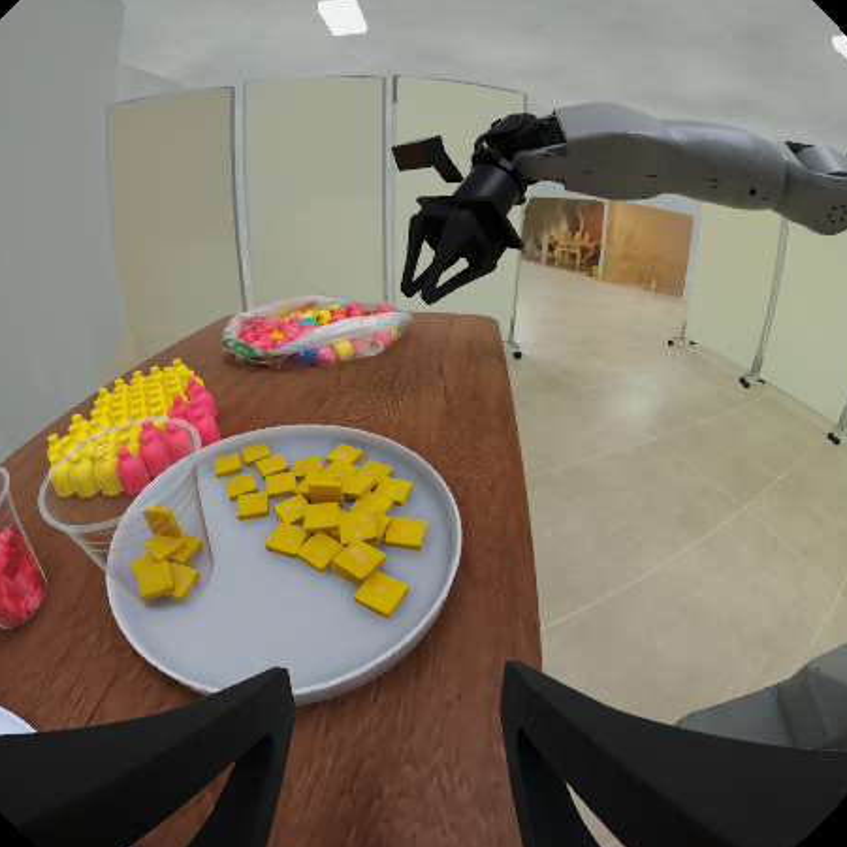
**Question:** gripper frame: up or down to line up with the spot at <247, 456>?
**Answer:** up

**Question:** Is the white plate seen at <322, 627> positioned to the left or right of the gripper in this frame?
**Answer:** left

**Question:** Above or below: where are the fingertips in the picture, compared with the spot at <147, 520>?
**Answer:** below

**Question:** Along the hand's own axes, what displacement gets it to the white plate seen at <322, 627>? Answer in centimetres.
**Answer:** 4.4 cm to the left, 5.7 cm down and 11.2 cm forward

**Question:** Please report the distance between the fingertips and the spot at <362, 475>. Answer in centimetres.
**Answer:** 22.4 cm

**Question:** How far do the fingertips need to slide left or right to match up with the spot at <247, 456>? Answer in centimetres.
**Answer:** 13.5 cm to the left

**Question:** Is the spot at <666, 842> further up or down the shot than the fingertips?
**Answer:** down

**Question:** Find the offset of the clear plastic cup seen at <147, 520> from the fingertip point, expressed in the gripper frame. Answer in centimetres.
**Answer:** 11.4 cm to the left, 0.8 cm up and 7.6 cm forward

